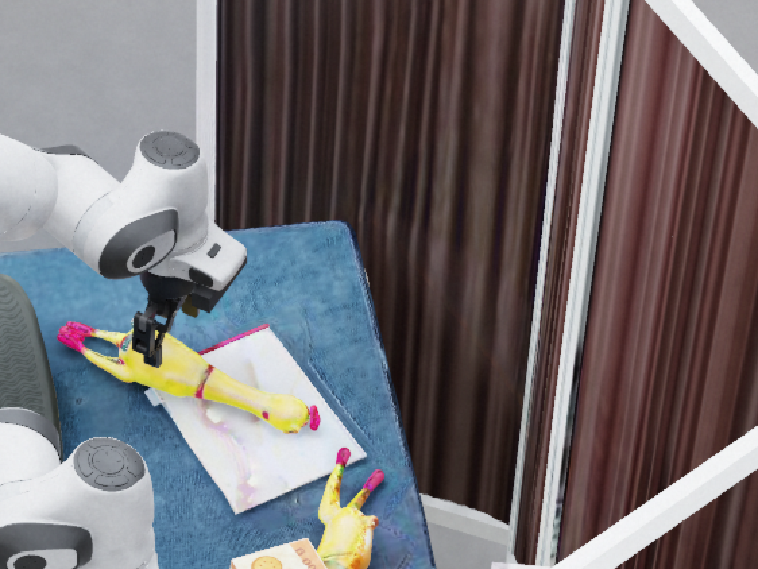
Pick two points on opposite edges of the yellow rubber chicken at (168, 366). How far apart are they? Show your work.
Real size ≈ 34.7 cm
Edge pixels: (65, 326), (319, 424)
Size in pixels = √((319 - 65)² + (424 - 326)²) = 272 px
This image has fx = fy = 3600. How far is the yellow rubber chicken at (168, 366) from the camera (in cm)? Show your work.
Depth = focal length · real size / size in pixels = 3600 · 34.7 / 272 = 459.3 cm
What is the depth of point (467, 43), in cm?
440.1
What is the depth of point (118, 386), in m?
4.414
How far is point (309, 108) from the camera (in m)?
4.567
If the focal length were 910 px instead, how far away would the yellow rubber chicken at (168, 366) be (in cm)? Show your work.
Depth = focal length · real size / size in pixels = 910 · 34.7 / 272 = 116.1 cm
